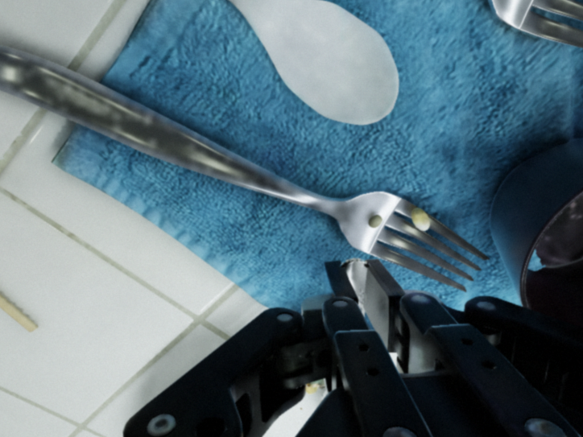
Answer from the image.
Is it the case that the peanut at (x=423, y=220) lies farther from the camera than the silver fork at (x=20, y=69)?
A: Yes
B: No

A

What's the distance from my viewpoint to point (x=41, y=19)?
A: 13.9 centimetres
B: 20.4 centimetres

A

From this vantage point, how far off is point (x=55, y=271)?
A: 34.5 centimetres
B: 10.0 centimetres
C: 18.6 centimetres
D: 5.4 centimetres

C

